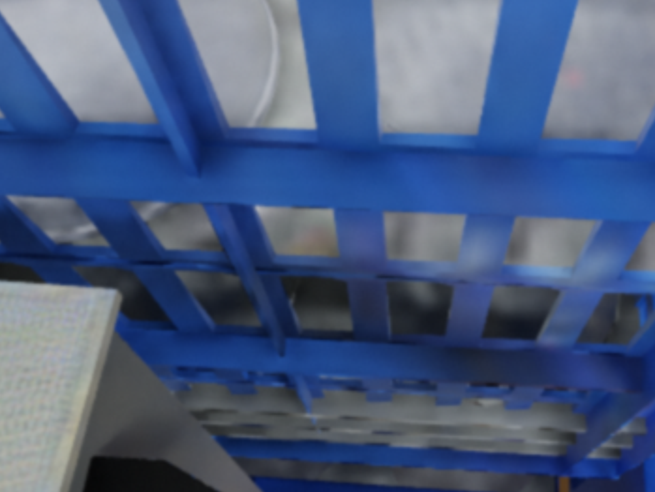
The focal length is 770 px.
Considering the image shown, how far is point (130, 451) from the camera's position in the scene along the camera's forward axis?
0.426ft

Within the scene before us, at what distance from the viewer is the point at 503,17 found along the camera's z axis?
11.3cm

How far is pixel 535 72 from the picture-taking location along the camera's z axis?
0.123 metres

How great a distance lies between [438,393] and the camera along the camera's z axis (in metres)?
0.303

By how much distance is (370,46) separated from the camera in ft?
0.406

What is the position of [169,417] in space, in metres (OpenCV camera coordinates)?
(-0.029, 0.032, 0.147)

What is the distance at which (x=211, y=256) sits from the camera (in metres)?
0.207

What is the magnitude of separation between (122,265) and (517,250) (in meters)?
0.106

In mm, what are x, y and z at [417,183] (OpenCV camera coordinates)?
(17, -12, 146)

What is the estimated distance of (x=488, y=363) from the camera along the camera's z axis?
9.68 inches

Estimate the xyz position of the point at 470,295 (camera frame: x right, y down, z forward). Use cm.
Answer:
(4.0, 1.4, 21.0)

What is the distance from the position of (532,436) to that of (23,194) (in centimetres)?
24.6

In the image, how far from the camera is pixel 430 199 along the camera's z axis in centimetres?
14.5

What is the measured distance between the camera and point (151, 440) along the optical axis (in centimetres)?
13.9
